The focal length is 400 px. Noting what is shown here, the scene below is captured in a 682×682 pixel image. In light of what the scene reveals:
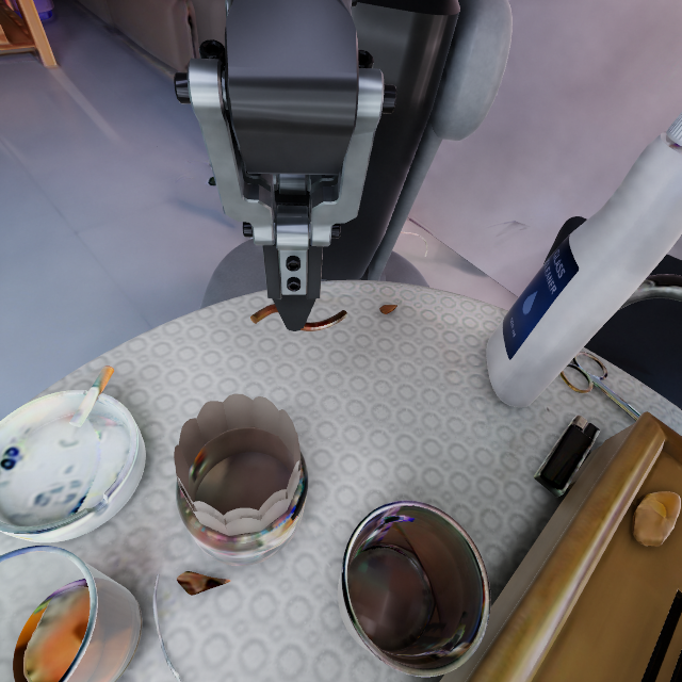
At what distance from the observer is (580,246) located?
255 mm

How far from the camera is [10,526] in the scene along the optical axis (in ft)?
0.717

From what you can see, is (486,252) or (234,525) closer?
(234,525)

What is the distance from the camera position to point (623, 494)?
23.4 cm

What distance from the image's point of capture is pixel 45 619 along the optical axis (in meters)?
0.191

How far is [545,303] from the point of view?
0.924 feet

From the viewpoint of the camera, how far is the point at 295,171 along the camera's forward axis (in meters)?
0.101

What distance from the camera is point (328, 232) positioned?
4.69 inches

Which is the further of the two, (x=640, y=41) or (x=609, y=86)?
(x=609, y=86)

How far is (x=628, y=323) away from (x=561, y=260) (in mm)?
619

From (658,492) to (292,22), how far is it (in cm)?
29.5

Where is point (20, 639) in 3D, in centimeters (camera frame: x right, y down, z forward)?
(-15.4, 14.4, 19.4)

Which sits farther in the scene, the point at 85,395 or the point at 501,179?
the point at 501,179

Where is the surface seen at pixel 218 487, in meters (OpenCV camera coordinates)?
(-0.081, 0.098, 0.269)

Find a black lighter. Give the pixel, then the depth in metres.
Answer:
(567, 450), 0.317 metres

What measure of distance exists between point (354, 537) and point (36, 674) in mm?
150

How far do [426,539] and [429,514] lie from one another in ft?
0.091

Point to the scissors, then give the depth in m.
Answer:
[603,389], 0.365 m

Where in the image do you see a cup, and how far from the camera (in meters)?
[222, 469], 0.276 meters

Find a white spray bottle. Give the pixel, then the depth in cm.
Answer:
[580,306], 25.7 cm

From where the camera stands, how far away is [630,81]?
0.913 meters
